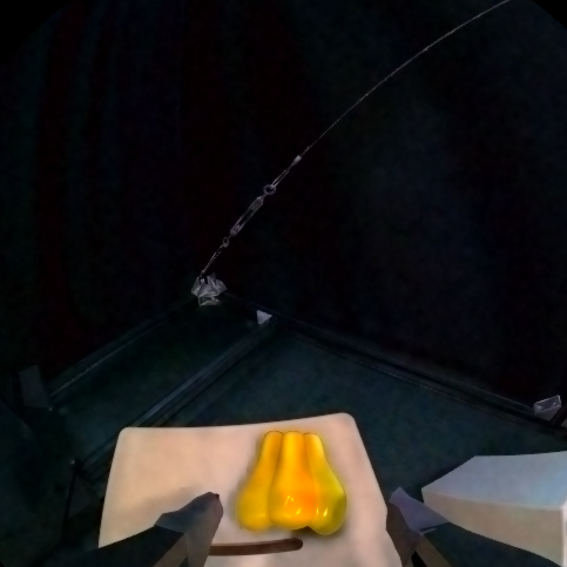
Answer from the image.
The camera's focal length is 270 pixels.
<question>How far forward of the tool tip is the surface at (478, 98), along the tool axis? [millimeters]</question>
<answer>That'd be 121 mm.</answer>
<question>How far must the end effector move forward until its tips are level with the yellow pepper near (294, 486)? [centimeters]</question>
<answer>1.1 cm from the fingertips.</answer>
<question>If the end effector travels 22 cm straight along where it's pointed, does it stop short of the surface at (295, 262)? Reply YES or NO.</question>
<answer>YES</answer>
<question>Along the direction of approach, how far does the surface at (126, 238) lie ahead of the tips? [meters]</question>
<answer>0.262 m along the approach axis.</answer>
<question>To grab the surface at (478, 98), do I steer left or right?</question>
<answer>Easy: right.</answer>
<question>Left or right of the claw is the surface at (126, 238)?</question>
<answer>I'd say left.</answer>
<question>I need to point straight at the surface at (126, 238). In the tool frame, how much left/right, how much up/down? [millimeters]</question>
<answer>It's 248 mm left and 125 mm up.</answer>
